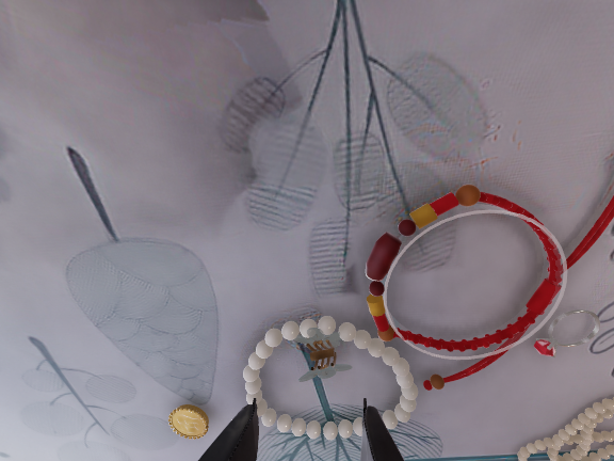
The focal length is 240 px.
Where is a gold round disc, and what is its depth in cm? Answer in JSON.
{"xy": [183, 418], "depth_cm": 12.0}
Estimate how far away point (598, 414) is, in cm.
11.0
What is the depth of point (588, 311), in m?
0.092
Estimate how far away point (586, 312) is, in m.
0.091
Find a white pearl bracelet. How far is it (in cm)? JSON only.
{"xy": [326, 321], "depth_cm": 9.5}
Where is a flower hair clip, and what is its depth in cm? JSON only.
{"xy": [321, 340], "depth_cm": 9.8}
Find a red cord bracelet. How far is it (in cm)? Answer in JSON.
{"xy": [450, 206], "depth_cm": 7.1}
